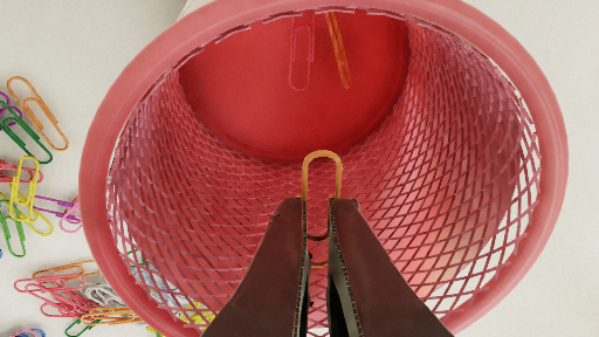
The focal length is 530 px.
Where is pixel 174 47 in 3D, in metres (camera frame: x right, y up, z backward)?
(-0.019, 0.019, -0.082)

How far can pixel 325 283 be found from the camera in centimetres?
14.8

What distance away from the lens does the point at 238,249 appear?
152 mm

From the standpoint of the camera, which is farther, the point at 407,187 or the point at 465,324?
the point at 407,187

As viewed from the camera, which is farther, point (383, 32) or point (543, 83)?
point (383, 32)

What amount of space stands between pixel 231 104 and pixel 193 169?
0.109 feet

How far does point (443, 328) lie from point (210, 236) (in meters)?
0.094

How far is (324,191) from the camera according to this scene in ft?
0.596

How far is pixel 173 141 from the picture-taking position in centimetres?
15.9

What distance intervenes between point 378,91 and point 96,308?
150 mm

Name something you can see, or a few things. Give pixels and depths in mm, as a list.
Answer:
- pink rimmed white cup (440, 153): 151 mm
- yellow paper clip (31, 194): 202 mm
- orange paper clip (319, 239): 105 mm
- red paper clip (54, 279): 224 mm

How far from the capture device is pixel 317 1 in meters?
0.079

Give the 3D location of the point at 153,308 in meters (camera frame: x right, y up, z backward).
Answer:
(-0.031, -0.030, -0.114)

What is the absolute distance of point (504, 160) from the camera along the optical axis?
4.68 inches

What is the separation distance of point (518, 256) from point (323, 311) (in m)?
0.051

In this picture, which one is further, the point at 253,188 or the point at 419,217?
the point at 253,188

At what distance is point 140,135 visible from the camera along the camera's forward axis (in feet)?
0.402

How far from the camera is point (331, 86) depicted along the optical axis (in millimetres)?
184
